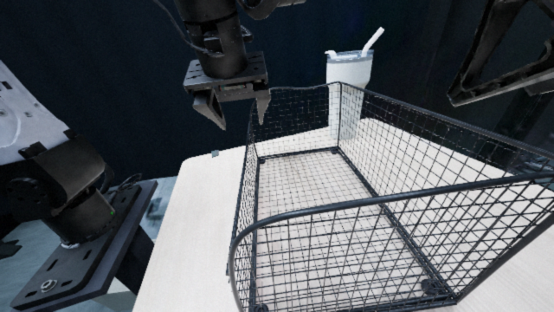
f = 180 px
[INFO] line length the black wire basket at column 439, row 297 to the spot at pixel column 241, row 87 (cm): 30.3
[INFO] lens-to-black wire basket at column 439, row 297 distance (cm): 17.3
[INFO] the spot at pixel column 127, row 226 depth estimate (cm): 28.9
